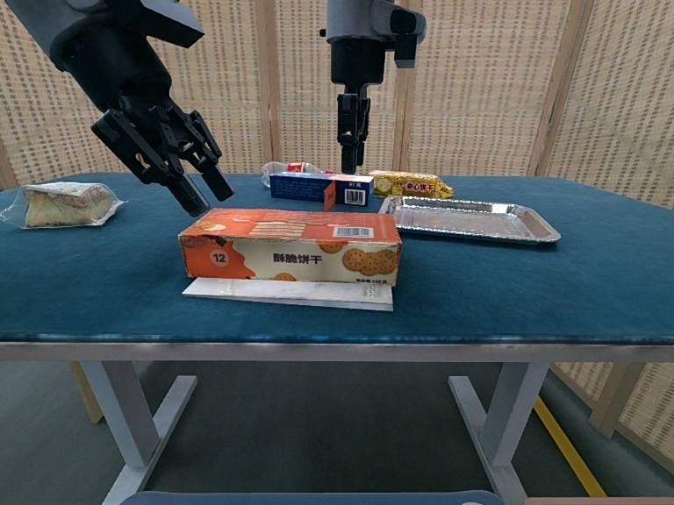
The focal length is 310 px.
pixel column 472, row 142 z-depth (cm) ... 113
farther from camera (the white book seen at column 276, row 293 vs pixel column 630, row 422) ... pixel column 630, row 422
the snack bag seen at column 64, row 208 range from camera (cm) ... 46
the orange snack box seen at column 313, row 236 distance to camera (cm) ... 31
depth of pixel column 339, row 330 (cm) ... 26
